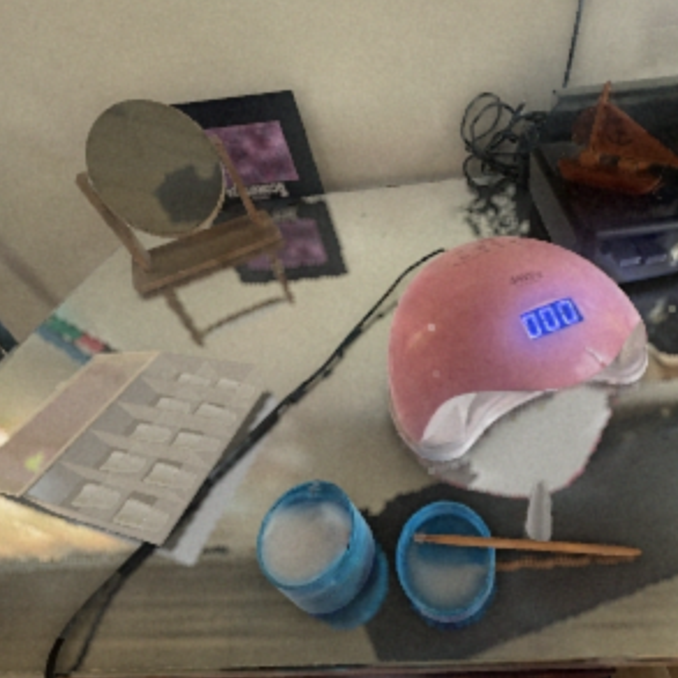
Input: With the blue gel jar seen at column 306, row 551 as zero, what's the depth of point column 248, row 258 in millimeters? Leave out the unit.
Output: 333
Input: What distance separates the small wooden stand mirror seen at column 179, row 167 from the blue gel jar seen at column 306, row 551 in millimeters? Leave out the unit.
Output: 459
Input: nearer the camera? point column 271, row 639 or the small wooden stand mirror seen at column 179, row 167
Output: point column 271, row 639
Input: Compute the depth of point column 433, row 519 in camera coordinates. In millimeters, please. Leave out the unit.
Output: 270
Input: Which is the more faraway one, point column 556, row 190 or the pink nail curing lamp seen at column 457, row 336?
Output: point column 556, row 190
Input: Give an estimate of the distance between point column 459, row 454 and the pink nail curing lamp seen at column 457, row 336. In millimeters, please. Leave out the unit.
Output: 93
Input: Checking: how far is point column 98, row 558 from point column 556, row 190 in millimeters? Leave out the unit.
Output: 495
